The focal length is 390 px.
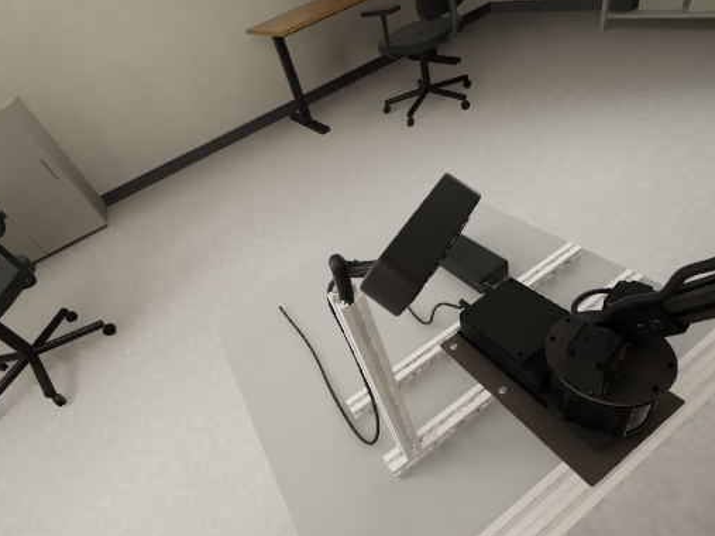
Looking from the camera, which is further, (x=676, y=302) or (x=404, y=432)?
(x=404, y=432)

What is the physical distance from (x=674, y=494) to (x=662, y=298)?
908 millimetres

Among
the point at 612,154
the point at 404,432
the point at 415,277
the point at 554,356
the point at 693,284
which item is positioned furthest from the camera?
the point at 612,154

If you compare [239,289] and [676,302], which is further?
[239,289]

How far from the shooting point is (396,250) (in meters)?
0.176

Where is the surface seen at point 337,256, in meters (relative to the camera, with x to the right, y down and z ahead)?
(-0.012, -0.007, 0.243)

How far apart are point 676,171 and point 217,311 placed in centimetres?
202.7

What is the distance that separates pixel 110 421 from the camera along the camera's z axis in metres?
1.453

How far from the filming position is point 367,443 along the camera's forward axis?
0.452 meters

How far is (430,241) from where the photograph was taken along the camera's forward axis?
184 millimetres

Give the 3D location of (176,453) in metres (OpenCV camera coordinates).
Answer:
(-0.603, 0.619, 1.277)

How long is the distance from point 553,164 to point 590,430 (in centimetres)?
179.1

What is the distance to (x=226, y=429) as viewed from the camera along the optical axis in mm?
1295

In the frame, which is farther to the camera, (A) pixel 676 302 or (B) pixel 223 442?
(B) pixel 223 442

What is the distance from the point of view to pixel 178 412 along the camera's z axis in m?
1.399

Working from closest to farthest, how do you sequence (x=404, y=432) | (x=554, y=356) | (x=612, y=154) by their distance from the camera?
(x=554, y=356) < (x=404, y=432) < (x=612, y=154)

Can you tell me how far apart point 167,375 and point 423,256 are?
1647 mm

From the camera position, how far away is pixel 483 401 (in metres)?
0.446

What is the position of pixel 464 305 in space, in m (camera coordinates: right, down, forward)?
(0.136, 0.048, 0.501)

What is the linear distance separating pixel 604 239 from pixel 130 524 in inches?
72.68

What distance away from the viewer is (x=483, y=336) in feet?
1.482

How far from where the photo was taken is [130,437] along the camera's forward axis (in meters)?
1.372

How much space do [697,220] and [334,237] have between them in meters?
1.410
